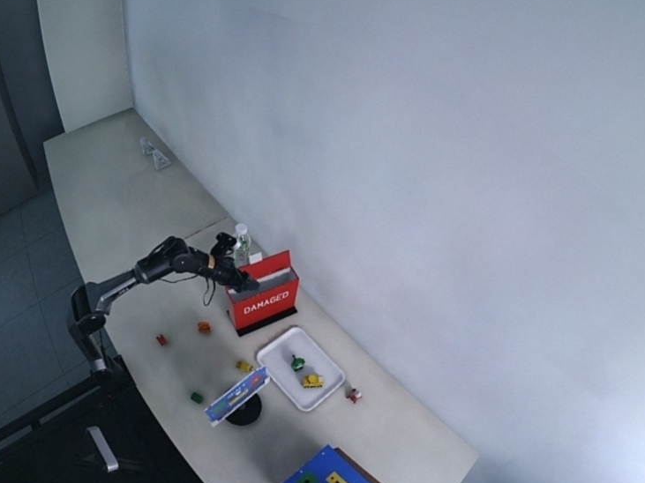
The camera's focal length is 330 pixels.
The upright panel at (219, 411): less than 37 cm from camera? (Y/N)
N
The stand at (246, 415): less than 50 cm from camera? (Y/N)
N
The white tray at (281, 367): less than 200 cm from camera? (Y/N)
Y
Point (356, 204): less than 40 cm from camera? (Y/N)
N
Point (112, 54): less than 400 cm from camera? (Y/N)
Y
Point (180, 229): less than 230 cm from camera? (Y/N)
Y
What depth would a depth sensor at the camera report for point (485, 391)? Roughly is fine.
Roughly 76 cm.
